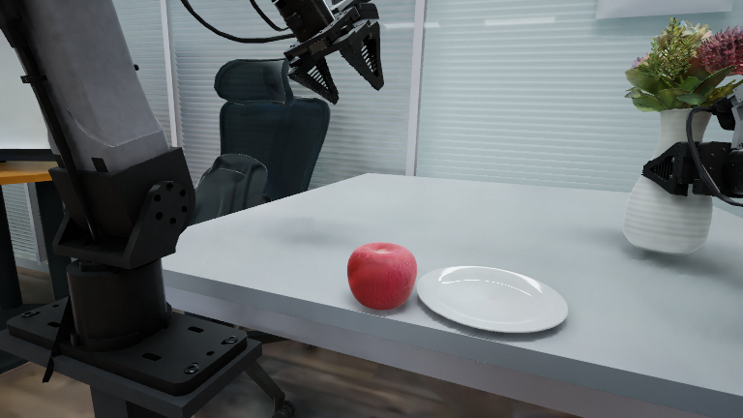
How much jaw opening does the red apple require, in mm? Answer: 71 mm
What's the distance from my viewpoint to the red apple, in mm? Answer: 364 mm
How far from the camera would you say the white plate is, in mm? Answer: 390 mm
